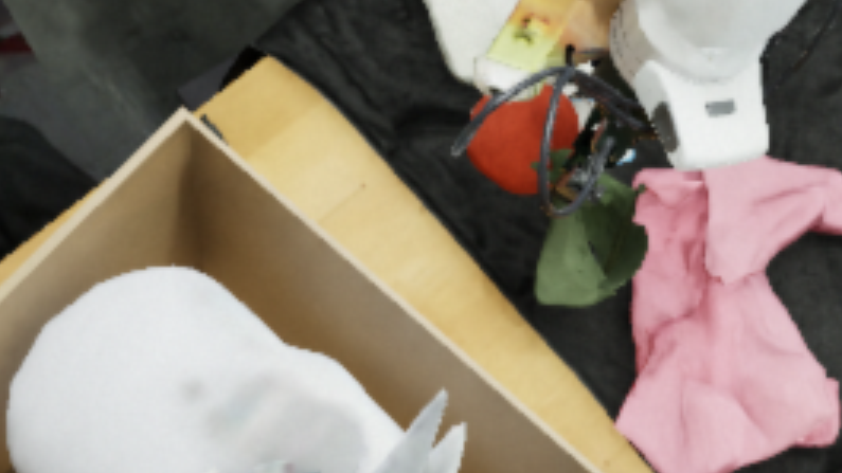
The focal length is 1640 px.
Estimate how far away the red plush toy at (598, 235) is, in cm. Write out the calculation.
Real size ≈ 9.8 cm
Endpoints: (577, 307), (615, 181)
Size in pixels = √((615 − 577)² + (307 − 181)²) = 132 px
Depth = focal length × real size / size in pixels = 1640 × 9.8 / 132 = 121.8 cm
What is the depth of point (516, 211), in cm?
135.1
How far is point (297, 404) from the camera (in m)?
0.96
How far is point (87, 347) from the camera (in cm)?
97.2
